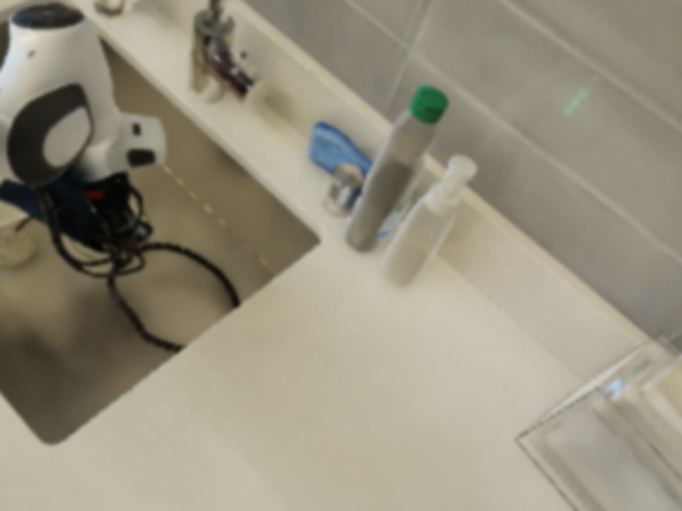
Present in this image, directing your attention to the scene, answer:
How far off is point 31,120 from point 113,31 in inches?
15.96

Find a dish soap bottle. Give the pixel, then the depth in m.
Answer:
[384,208], 0.751 m

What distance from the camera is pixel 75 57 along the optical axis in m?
0.63

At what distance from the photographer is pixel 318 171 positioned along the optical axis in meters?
0.89

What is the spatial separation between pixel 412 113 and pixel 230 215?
0.39 metres

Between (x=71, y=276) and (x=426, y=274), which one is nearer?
(x=426, y=274)

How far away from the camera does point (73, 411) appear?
790mm

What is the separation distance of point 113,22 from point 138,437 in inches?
24.16

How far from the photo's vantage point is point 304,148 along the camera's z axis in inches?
35.60

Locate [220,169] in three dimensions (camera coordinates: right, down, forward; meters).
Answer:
(-0.176, -0.116, 0.925)

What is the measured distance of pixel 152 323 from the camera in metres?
0.89

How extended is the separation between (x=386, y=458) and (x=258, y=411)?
0.14 metres

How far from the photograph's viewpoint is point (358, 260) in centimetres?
82.5

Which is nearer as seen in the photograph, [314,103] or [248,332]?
[248,332]

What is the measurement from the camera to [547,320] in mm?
798

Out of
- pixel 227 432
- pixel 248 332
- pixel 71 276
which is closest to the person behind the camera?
pixel 227 432

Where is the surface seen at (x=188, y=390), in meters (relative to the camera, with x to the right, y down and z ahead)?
(-0.166, 0.145, 0.675)

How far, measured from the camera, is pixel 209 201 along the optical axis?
3.276 ft
